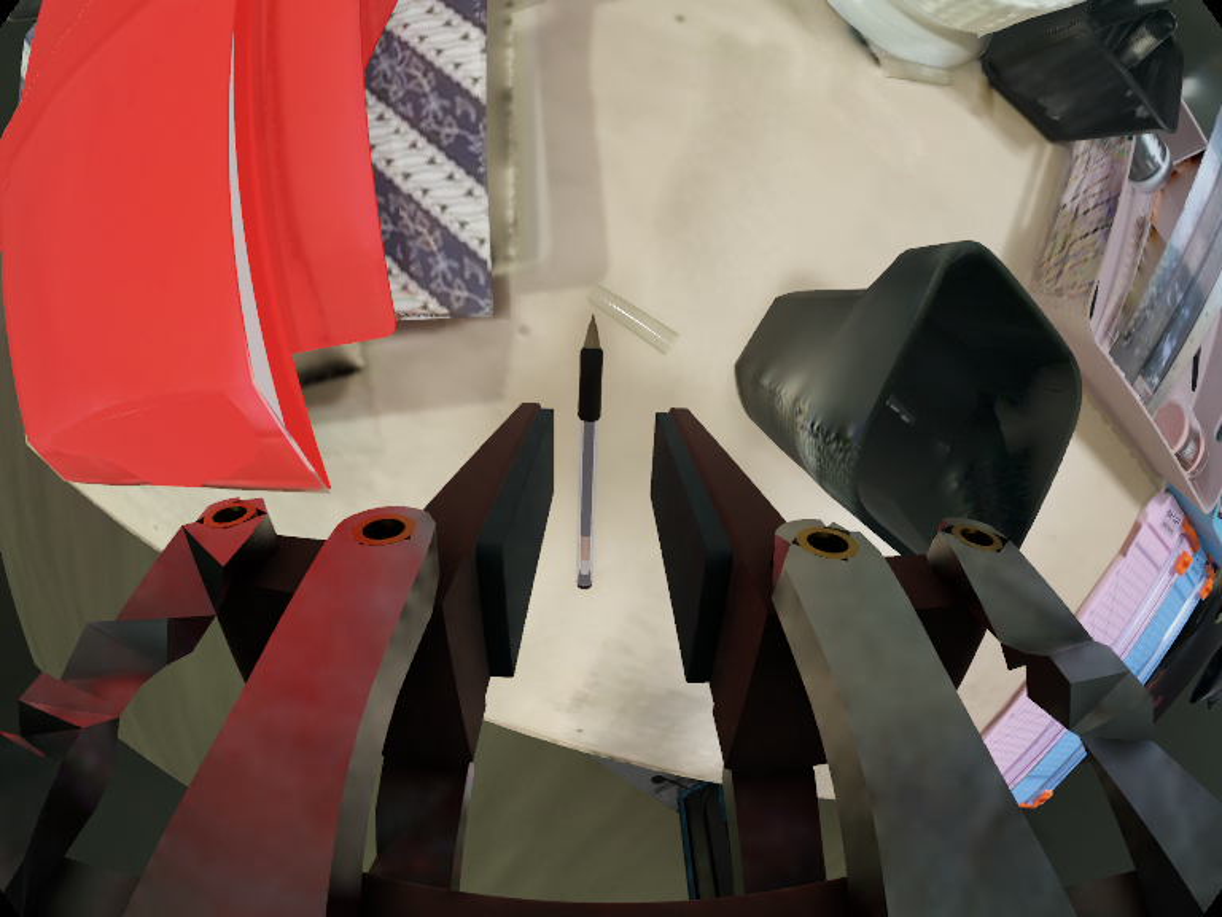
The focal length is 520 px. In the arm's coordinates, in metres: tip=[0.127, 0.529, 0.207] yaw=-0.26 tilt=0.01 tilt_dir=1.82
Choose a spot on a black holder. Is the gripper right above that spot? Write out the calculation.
Black holder: at (923, 351)
Going straight down, the gripper lands at: (606, 358)
Error right in the image ≈ 0.110 m
Error up in the image ≈ 0.024 m
Image right, in the arm's axes = (cos(yaw), sin(yaw)) = (cos(-0.26), sin(-0.26)) = (0.966, -0.257)
Image up, in the arm's axes = (-sin(yaw), cos(yaw)) = (0.257, 0.966)
Move = error right · image right + error up · image up = 0.110 · (0.966, -0.257) + 0.024 · (0.257, 0.966) = (0.112, -0.005) m
Target = tip + move = (0.127, 0.529) + (0.112, -0.005) = (0.239, 0.524) m
Length of the move = √(0.112² + (-0.005)²) = 0.112 m
Lined up (within 0.02 m)? 0.112 ≥ 0.02, so no
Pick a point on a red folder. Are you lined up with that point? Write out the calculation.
Red folder: at (143, 288)
Going straight down, the gripper lands at: (606, 358)
Error right in the image ≈ -0.195 m
Error up in the image ≈ 0.048 m
Image right, in the arm's axes = (cos(yaw), sin(yaw)) = (cos(-0.26), sin(-0.26)) = (0.966, -0.257)
Image up, in the arm's axes = (-sin(yaw), cos(yaw)) = (0.257, 0.966)
Move = error right · image right + error up · image up = -0.195 · (0.966, -0.257) + 0.048 · (0.257, 0.966) = (-0.176, 0.096) m
Target = tip + move = (0.127, 0.529) + (-0.176, 0.096) = (-0.049, 0.625) m
Length of the move = √((-0.176)² + 0.096²) = 0.200 m
Lined up (within 0.02 m)? 0.200 ≥ 0.02, so no
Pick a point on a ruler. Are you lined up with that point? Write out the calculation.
Ruler: at (1146, 346)
Going straight down, the gripper lands at: (606, 358)
Error right in the image ≈ 0.381 m
Error up in the image ≈ 0.054 m
Image right, in the arm's axes = (cos(yaw), sin(yaw)) = (cos(-0.26), sin(-0.26)) = (0.966, -0.257)
Image up, in the arm's axes = (-sin(yaw), cos(yaw)) = (0.257, 0.966)
Move = error right · image right + error up · image up = 0.381 · (0.966, -0.257) + 0.054 · (0.257, 0.966) = (0.382, -0.046) m
Target = tip + move = (0.127, 0.529) + (0.382, -0.046) = (0.509, 0.483) m
Length of the move = √(0.382² + (-0.046)²) = 0.385 m
Lined up (within 0.02 m)? 0.385 ≥ 0.02, so no
